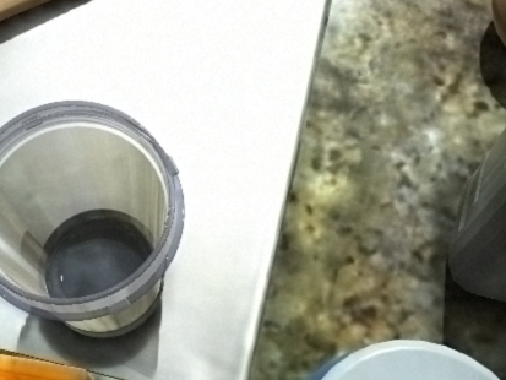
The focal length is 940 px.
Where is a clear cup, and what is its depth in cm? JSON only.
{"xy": [69, 196], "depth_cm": 53.3}
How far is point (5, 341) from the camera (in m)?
0.568
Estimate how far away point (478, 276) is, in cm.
37.1
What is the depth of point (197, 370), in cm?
55.1
